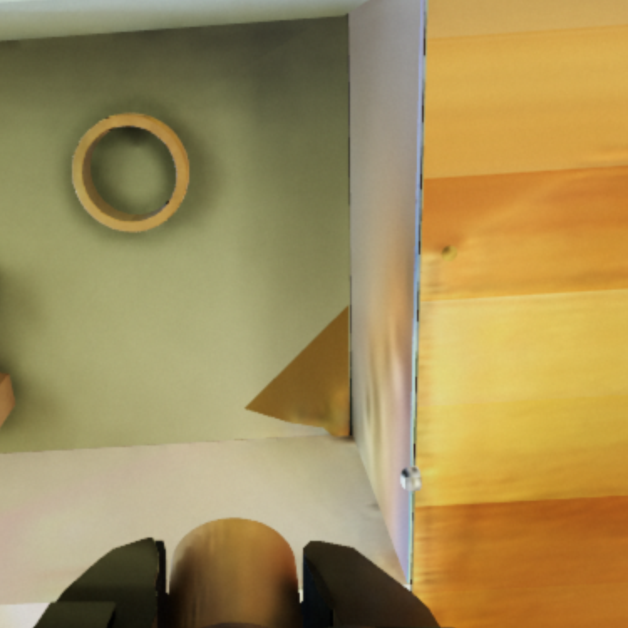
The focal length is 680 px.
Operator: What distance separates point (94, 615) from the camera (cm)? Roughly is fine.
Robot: 10 centimetres
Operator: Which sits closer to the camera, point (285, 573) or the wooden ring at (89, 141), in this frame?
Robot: point (285, 573)
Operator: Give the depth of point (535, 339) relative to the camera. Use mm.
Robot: 183 millimetres
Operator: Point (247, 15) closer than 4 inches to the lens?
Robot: no
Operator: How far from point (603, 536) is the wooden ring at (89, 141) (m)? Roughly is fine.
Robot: 0.20 metres
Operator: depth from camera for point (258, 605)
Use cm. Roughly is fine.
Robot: 13 centimetres
